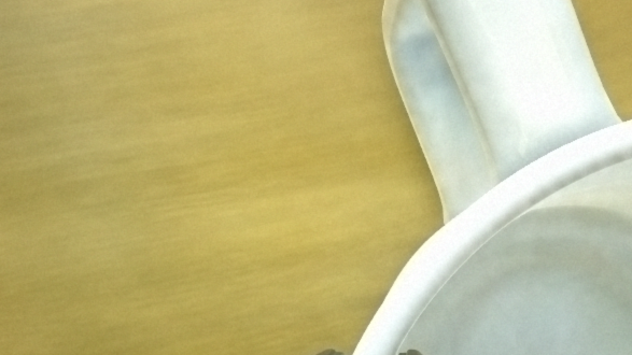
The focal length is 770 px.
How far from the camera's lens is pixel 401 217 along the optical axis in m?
0.17

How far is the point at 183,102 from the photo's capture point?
0.551 feet

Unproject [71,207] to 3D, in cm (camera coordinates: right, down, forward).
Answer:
(-4.9, 0.7, 16.8)

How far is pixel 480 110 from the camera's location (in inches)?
3.46

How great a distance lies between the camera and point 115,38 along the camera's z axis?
0.17m

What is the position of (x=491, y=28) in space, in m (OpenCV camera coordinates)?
(0.020, -0.017, 0.087)

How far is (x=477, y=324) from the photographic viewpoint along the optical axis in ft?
0.53

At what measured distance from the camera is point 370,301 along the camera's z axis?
0.544 ft

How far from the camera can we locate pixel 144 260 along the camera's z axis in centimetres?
16.7

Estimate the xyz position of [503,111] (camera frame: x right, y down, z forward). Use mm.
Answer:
(21, -8, 87)

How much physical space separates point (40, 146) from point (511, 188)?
0.12 m

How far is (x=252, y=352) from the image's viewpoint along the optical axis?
0.546ft

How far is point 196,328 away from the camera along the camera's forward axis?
16.7 cm
